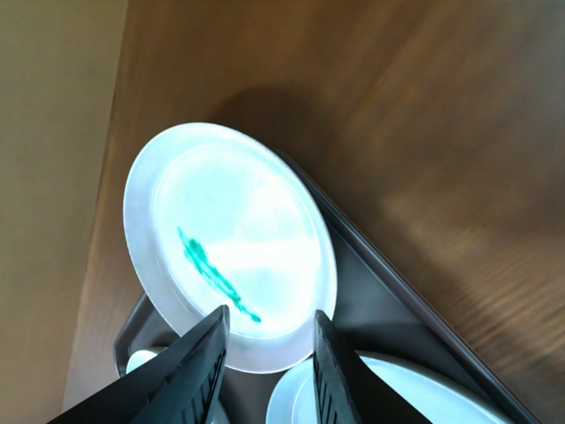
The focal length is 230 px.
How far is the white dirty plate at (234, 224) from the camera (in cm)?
15.6
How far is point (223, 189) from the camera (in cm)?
16.8
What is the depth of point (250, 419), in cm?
21.7
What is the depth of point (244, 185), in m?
0.159
